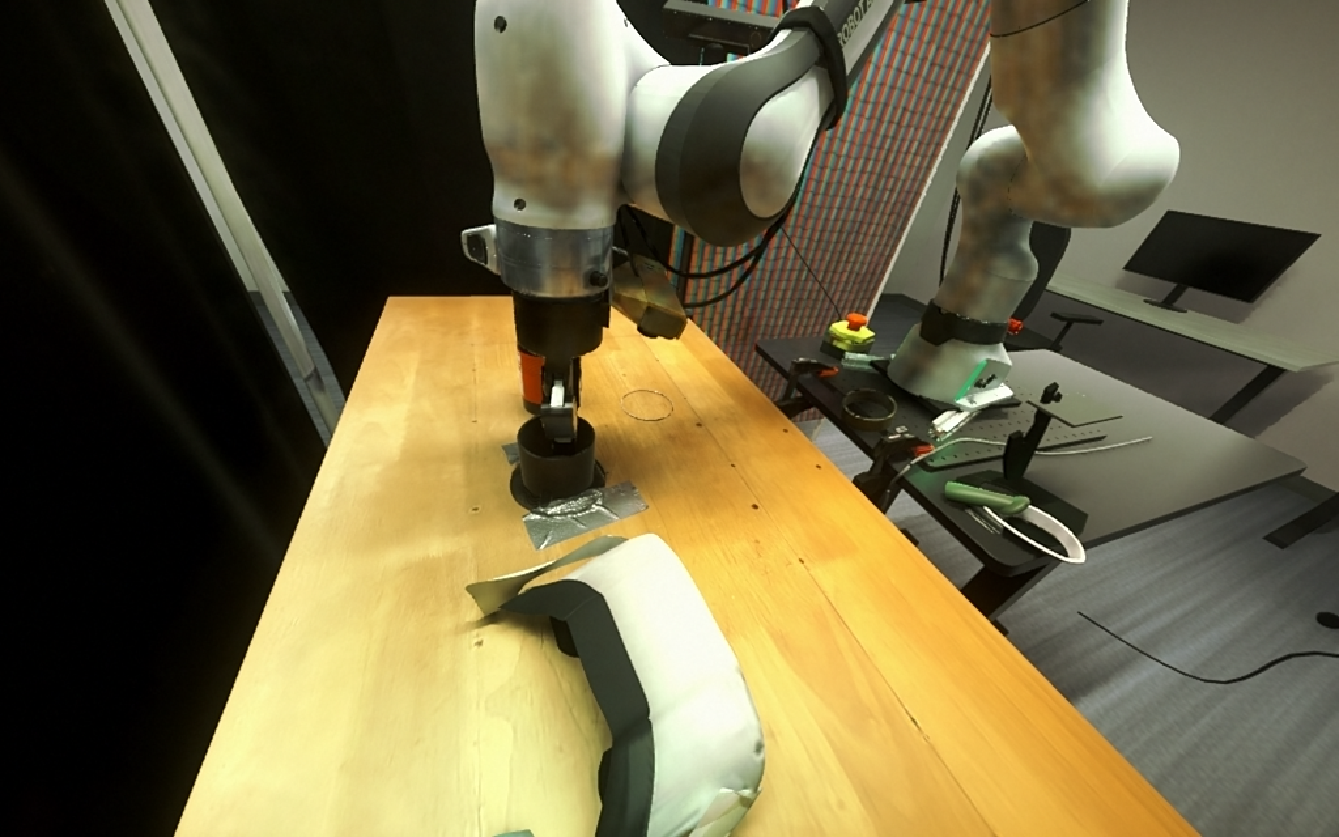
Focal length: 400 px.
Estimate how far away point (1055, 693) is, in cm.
33.7
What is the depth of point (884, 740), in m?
0.293
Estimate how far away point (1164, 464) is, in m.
0.694
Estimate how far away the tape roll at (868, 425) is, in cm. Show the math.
Physical size ≈ 8.6 cm
Edges: (841, 409), (896, 409)
Size in the image = 896 - 841 = 55 px
Distance = focal length × physical size / size in the image = 400 × 8.6 / 55 = 62.5 cm
